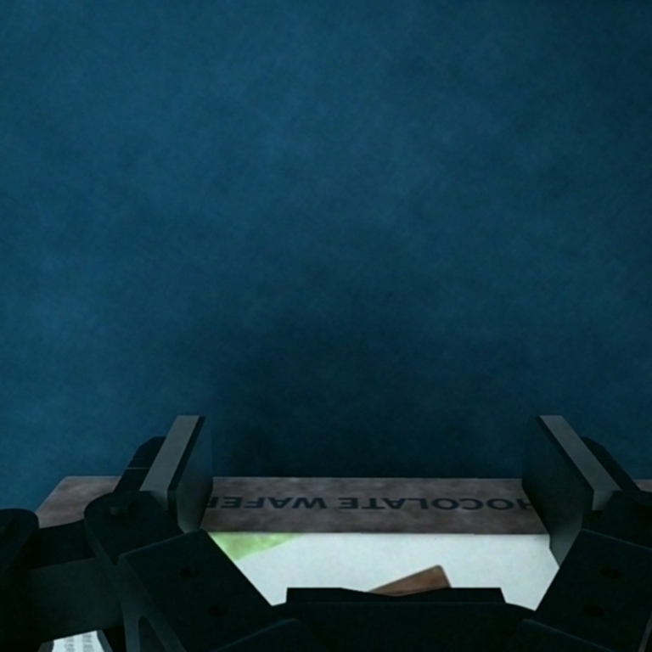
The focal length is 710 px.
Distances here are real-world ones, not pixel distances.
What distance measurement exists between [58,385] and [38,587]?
0.328 feet

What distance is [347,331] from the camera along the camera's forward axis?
0.198 meters

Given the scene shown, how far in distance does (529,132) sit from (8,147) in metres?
0.132

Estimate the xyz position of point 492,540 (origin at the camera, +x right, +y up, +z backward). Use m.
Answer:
(0.035, -0.045, -0.148)

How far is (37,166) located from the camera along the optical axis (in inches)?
7.21

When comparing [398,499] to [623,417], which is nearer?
[398,499]

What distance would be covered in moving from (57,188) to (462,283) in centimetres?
11.0

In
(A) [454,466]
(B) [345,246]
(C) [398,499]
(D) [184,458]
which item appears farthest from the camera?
(A) [454,466]

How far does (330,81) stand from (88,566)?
0.402ft

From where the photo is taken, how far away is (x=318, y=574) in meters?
0.151

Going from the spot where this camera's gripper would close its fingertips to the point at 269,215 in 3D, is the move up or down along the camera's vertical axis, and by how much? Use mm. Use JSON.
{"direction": "up", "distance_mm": 58}

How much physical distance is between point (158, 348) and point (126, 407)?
0.070 ft

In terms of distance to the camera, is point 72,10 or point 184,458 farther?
point 72,10

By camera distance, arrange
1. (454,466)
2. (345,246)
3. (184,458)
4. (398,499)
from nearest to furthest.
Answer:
(184,458)
(398,499)
(345,246)
(454,466)

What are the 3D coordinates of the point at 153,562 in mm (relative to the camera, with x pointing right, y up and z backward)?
(-24, -32, -97)

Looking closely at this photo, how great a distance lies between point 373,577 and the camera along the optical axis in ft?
0.496

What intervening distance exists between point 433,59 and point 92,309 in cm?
11.1

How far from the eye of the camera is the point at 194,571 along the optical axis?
9.6cm

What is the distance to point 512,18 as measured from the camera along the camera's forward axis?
0.556 ft

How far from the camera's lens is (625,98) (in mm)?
176

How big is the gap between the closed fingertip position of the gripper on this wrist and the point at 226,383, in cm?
5.4

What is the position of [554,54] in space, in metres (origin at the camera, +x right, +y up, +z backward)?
(0.056, 0.066, -0.172)

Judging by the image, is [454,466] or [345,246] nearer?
[345,246]

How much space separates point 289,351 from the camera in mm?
200

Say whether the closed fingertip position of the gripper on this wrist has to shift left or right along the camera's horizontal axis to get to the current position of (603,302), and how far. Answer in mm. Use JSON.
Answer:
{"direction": "right", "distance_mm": 66}

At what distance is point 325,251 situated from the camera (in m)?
0.190

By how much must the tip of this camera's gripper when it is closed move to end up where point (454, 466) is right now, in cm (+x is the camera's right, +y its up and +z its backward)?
(2.9, -1.3, -4.5)
